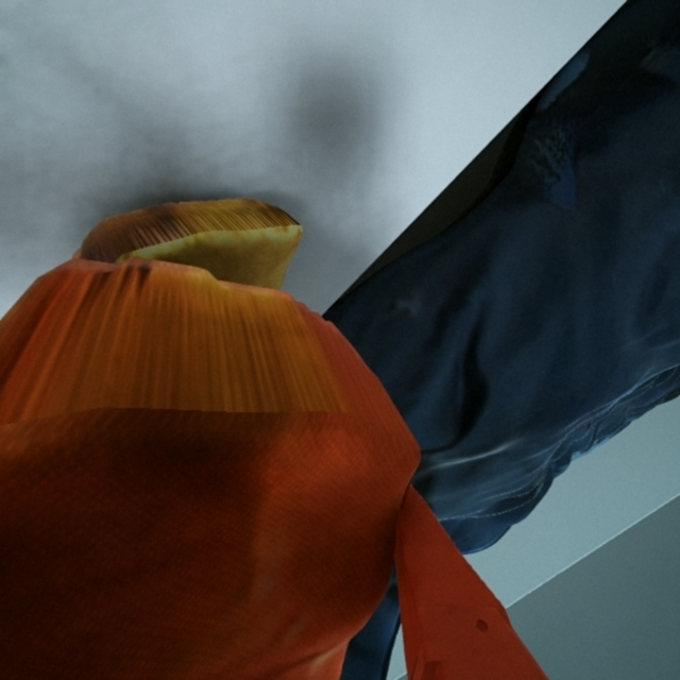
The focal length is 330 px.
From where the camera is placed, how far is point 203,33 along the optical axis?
0.119 metres

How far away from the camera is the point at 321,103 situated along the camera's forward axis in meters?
0.147

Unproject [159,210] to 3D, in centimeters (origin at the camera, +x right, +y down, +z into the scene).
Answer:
(-6.3, -4.5, 11.7)

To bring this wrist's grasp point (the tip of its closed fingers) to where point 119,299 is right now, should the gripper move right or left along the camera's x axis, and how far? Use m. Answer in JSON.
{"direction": "left", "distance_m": 0.026}

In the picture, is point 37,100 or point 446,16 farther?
point 446,16

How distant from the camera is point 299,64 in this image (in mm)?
135

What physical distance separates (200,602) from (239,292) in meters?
0.048

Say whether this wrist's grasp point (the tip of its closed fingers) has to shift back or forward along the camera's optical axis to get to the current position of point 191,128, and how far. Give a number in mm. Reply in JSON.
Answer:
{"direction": "forward", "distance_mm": 52}

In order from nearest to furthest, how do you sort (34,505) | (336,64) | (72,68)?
(34,505)
(72,68)
(336,64)

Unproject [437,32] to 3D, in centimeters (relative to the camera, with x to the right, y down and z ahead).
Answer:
(4.3, -13.6, 14.8)

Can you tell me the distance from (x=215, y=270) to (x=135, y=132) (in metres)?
0.072

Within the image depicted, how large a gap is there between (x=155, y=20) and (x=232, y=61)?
2.6cm

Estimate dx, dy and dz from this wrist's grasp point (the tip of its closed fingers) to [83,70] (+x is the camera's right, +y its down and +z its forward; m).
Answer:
(-0.081, -0.123, 0.031)

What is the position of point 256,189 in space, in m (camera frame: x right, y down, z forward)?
(-0.039, -0.071, 0.158)

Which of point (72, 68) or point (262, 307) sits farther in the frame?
point (72, 68)

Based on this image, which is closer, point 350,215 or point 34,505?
point 34,505

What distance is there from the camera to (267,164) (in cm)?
15.3

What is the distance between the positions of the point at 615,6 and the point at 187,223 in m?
0.243

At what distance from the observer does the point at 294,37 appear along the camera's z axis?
0.130 m

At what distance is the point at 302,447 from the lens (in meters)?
0.043

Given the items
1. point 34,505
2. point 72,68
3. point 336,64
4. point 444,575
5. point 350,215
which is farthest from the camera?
point 350,215

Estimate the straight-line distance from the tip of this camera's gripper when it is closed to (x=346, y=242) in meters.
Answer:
0.144

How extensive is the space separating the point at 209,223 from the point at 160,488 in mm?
99

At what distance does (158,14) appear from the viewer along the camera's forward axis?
0.112 m

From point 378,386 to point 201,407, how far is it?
0.043 metres

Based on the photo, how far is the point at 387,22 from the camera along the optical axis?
138 millimetres

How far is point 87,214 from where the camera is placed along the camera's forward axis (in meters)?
0.138
